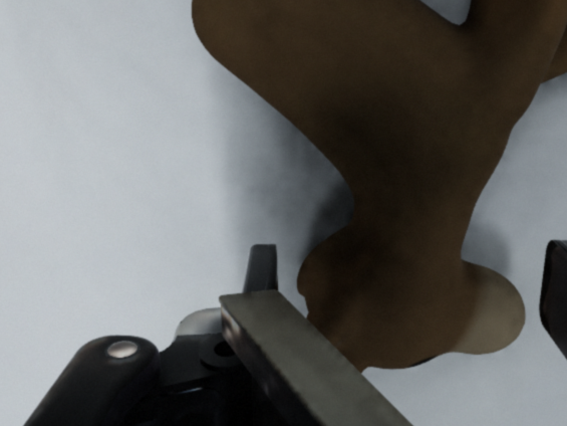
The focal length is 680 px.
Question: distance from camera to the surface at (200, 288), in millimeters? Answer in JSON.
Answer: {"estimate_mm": 261}

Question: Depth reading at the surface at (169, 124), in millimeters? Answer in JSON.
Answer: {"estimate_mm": 239}

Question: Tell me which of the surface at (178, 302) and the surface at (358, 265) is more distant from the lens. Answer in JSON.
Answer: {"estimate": "surface at (178, 302)"}

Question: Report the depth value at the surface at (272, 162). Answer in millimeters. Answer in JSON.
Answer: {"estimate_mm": 244}

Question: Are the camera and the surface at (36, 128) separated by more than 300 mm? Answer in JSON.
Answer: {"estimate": false}

